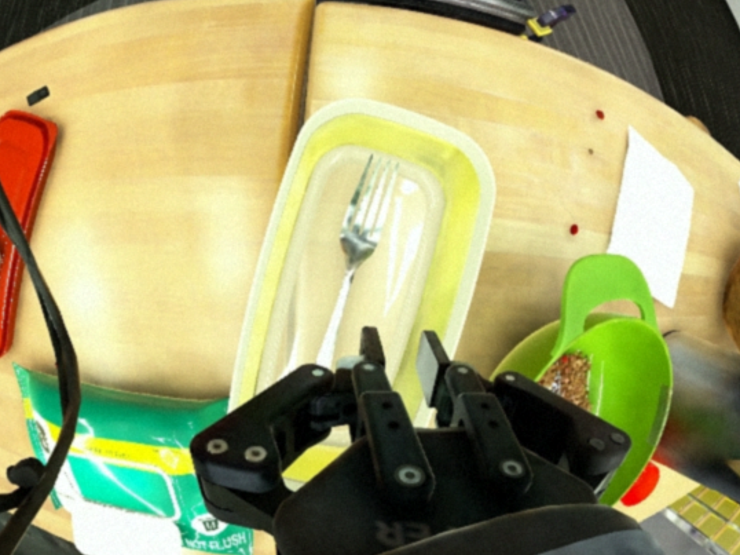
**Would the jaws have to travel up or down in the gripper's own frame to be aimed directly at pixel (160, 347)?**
down

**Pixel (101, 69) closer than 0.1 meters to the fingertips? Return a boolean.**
false

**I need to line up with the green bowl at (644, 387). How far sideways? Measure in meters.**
right: 0.232

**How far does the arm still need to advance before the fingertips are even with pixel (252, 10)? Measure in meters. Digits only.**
0.119

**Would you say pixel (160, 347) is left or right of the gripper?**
left

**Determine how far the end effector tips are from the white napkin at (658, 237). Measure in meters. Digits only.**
0.334

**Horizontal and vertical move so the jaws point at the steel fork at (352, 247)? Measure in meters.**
left: 0.019; up: 0.036

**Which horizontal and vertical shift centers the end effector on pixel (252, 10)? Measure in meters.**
left: 0.101; up: 0.235

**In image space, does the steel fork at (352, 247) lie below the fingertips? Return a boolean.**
false

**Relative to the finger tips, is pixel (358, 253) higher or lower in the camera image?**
higher

